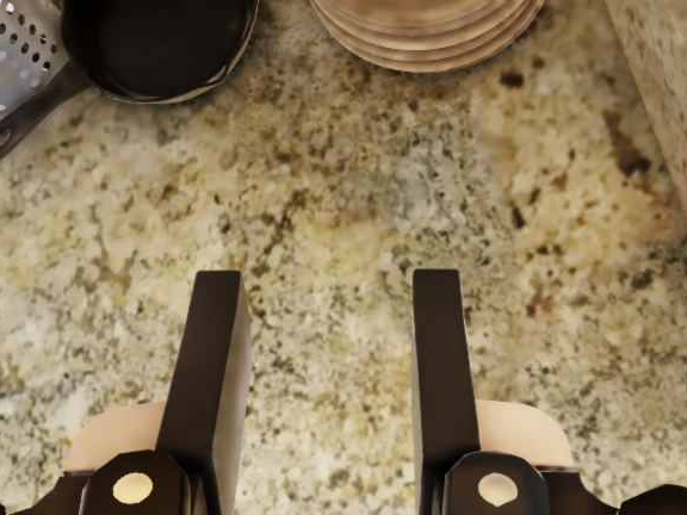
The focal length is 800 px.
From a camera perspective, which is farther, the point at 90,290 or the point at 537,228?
the point at 90,290

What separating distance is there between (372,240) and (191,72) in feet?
0.654

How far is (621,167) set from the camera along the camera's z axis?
1.865 feet

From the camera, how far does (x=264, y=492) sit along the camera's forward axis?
55.5 centimetres

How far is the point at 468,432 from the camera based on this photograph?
10.0 centimetres

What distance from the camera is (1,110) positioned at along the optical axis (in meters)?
0.656

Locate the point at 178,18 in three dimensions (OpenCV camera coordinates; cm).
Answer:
(-13.2, -19.1, 64.7)

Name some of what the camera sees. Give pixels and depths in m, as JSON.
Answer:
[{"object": "light brown round disc", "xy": [421, 44], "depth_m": 0.553}]

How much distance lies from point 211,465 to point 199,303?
0.028m

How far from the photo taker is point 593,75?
587 millimetres

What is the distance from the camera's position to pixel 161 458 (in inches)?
3.74

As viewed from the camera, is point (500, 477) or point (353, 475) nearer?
point (500, 477)

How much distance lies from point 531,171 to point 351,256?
14.4 centimetres

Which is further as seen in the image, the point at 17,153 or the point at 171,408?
the point at 17,153

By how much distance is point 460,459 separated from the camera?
9.5 centimetres

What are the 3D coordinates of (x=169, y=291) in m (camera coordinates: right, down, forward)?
(-0.129, 0.025, 0.599)

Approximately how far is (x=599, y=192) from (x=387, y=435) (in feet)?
0.744

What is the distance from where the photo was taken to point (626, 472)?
1.712 ft
